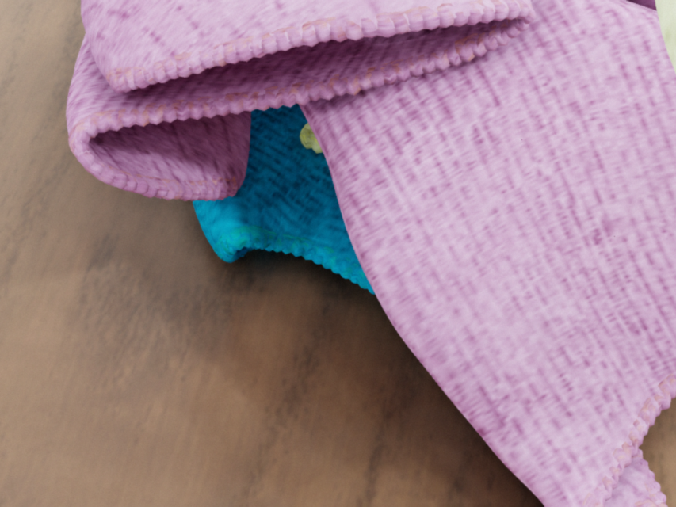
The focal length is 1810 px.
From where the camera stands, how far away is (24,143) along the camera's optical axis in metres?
0.430

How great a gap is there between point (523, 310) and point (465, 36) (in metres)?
0.053

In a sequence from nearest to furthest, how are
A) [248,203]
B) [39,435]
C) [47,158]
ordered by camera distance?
[39,435] → [248,203] → [47,158]

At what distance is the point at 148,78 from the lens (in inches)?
13.51

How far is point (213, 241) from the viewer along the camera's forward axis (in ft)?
1.271

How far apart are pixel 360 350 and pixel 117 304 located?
54 millimetres

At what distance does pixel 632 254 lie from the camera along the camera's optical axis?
35.1cm

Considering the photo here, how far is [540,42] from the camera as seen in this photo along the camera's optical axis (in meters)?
0.347

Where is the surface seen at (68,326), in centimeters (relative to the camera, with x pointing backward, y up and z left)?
(-38.4, -1.6, 5.7)

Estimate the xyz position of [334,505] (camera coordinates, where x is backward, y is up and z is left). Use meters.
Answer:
(-0.349, -0.049, 0.001)

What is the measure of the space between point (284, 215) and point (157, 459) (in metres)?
0.064

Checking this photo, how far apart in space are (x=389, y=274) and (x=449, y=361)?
20 millimetres

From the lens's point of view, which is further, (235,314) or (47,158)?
(47,158)

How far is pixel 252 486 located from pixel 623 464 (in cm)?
7.2

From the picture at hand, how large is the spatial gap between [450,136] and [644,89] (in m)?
0.040

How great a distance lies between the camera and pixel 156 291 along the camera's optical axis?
0.393 m

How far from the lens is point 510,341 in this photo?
336 millimetres

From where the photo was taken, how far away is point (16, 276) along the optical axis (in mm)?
395

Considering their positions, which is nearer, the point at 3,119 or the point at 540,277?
the point at 540,277

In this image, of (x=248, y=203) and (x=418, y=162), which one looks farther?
(x=248, y=203)

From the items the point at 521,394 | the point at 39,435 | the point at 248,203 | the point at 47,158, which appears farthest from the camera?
the point at 47,158

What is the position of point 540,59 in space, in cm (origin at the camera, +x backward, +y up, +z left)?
(-34.7, 3.7, -3.9)

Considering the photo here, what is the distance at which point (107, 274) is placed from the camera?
396mm
